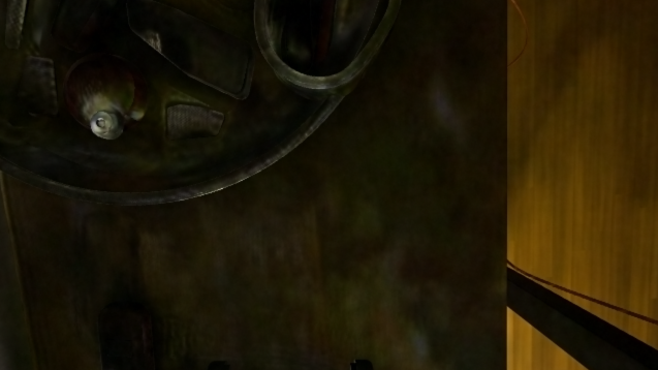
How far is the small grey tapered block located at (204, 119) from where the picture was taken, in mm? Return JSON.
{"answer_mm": 173}

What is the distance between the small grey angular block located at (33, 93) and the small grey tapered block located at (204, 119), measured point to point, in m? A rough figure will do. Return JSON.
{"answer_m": 0.10}

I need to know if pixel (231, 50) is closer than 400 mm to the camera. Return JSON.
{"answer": true}

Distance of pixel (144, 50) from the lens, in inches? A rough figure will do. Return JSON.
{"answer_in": 7}

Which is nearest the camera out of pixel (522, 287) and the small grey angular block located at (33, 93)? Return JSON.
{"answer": "small grey angular block located at (33, 93)"}

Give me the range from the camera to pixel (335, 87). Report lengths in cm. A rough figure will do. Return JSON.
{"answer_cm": 14}

